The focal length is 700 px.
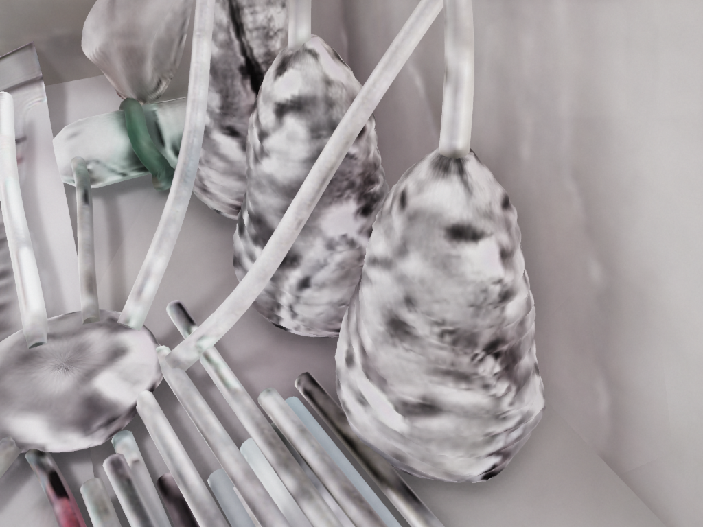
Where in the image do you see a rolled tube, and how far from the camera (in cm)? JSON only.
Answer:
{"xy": [195, 406], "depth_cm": 22.0}

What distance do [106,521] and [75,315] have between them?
87 millimetres

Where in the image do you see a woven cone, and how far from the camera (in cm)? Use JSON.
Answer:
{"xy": [449, 292], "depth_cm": 18.0}

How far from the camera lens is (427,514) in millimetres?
194

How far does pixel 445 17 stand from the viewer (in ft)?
0.556

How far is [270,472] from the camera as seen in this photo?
0.683ft

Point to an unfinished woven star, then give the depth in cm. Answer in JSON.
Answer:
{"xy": [86, 388], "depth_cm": 22.4}

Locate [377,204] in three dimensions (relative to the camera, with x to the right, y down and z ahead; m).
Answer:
(0.009, -0.021, 0.250)

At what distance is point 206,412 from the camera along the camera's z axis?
0.218 m

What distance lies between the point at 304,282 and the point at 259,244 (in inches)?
0.87

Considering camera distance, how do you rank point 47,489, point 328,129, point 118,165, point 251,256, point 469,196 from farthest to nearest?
point 118,165
point 251,256
point 328,129
point 47,489
point 469,196

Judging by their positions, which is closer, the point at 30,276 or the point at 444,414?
the point at 444,414

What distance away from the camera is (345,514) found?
0.643 ft

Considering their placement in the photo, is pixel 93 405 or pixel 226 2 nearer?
pixel 93 405

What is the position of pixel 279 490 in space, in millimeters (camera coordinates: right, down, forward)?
(-21, 66, 203)

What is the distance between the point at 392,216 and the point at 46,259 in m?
0.182

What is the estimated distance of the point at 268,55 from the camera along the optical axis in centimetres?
28.2

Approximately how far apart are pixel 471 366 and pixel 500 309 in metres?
0.017

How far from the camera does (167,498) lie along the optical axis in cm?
20.4

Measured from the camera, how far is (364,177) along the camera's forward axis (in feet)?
0.790
